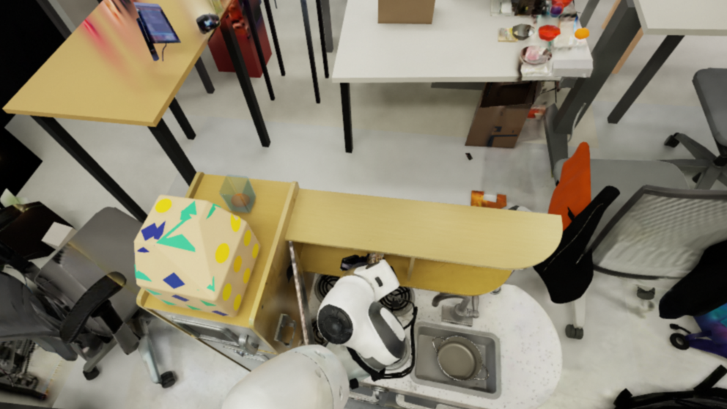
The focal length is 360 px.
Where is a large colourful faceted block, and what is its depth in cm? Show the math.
Pixel: (171, 264)
Endpoints: (137, 235), (251, 274)
Apparent size = √((251 - 137)² + (274 - 235)²) = 120 px
Actual size ≈ 24.0 cm
Depth = focal length × actual size / apparent size = 360 × 24.0 / 120 = 72.0 cm
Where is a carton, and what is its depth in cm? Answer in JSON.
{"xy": [407, 1], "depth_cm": 184.0}
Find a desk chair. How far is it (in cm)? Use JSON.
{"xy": [614, 204], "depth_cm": 138.7}
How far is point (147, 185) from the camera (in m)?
2.383
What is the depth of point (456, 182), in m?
2.083
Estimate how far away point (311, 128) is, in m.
2.453
